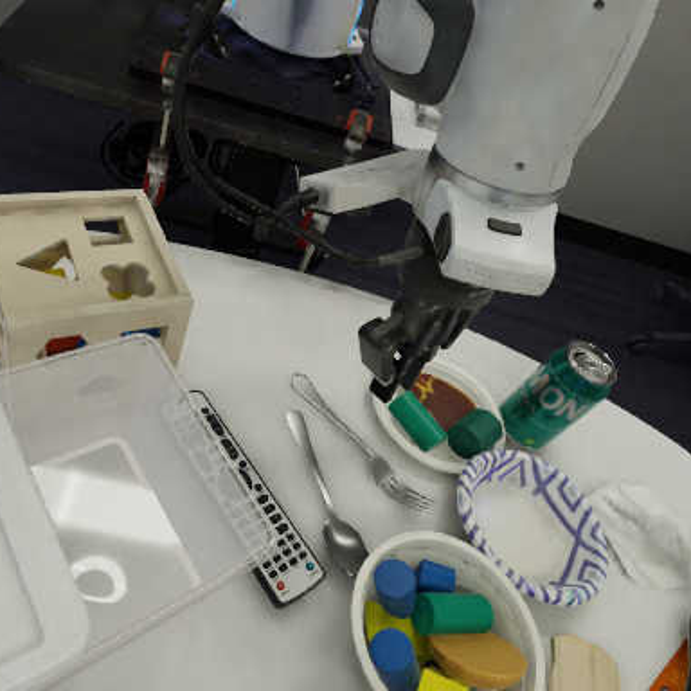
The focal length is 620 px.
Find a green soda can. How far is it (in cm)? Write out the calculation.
Location: (556, 385)
Edges: (513, 440), (602, 350)
Apparent size = sqrt((602 - 513)^2 + (440 - 350)^2) = 127 px
Real size ≈ 12.9 cm
Distance from the camera = focal length * real size / apparent size = 620 * 12.9 / 127 = 63.0 cm
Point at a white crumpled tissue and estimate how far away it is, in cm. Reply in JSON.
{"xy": [663, 535], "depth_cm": 61.6}
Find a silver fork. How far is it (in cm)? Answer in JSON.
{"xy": [308, 394], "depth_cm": 63.9}
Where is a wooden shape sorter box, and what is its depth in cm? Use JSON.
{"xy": [27, 222], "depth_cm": 50.8}
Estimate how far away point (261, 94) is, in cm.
69.7
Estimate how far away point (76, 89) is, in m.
0.645
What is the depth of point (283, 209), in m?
0.424
